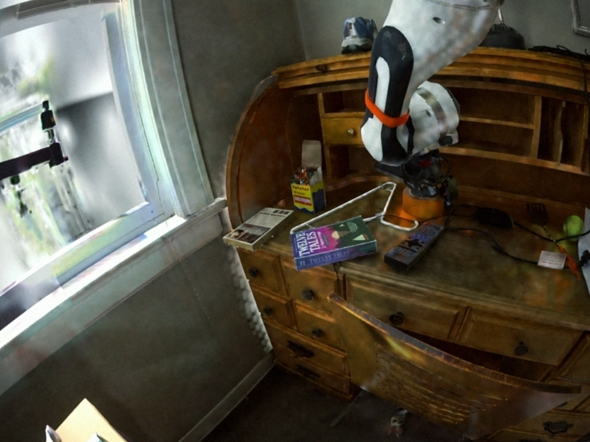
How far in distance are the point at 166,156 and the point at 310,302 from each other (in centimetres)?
51.2

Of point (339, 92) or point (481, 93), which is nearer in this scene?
point (481, 93)

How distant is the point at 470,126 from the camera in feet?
2.119

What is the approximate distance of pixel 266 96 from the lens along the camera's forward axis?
0.725 meters

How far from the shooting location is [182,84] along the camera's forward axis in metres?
0.555

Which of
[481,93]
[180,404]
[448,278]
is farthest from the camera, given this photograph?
[180,404]

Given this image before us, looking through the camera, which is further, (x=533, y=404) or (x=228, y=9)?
(x=228, y=9)

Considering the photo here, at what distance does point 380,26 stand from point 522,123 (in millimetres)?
567

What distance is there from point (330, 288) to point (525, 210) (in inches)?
23.57

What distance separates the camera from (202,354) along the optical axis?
761 millimetres

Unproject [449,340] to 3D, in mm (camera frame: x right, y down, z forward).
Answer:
(320, 247, 449)

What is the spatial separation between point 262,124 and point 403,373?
697 mm

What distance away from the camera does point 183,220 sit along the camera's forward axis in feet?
2.075

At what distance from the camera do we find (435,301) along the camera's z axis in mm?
435

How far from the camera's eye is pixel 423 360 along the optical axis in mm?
271

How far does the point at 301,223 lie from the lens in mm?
701

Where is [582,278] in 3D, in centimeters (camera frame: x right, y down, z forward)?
(57.9, 11.5, 30.1)
